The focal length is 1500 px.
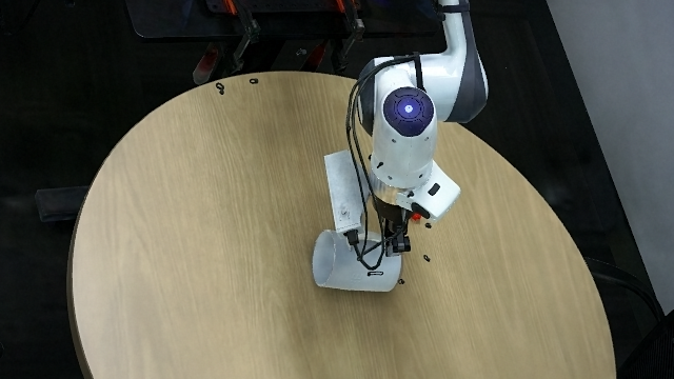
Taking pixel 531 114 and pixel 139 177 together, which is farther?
pixel 531 114

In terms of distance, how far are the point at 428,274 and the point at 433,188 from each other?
1.211 feet

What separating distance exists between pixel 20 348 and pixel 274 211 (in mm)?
781

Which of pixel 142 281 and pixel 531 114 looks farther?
pixel 531 114

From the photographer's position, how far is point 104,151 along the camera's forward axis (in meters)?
3.256

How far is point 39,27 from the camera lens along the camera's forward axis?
3.374 metres

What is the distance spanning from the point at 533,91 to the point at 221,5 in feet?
4.802

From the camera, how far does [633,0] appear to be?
11.767 ft

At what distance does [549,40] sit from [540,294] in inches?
59.44

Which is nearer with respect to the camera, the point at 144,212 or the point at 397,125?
the point at 397,125

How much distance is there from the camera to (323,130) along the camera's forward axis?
254.0 cm

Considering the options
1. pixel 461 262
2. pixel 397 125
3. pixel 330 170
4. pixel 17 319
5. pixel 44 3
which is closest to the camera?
pixel 397 125

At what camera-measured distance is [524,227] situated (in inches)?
101.92

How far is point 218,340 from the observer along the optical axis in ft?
7.340

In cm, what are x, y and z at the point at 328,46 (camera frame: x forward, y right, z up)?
(367.4, -2.2, 34.9)

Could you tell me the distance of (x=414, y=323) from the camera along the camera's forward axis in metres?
2.389

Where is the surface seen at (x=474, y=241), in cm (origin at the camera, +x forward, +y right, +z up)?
(252.9, 23.1, -8.8)

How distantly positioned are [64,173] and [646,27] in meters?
1.397

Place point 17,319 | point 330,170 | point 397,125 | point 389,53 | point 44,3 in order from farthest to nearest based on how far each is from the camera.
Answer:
point 389,53, point 44,3, point 17,319, point 330,170, point 397,125

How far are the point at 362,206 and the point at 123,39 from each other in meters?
1.470

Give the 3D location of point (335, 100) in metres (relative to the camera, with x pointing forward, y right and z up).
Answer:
(2.587, -0.003, 0.153)

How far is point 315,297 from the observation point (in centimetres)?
234.5

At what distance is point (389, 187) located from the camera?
210.1 centimetres
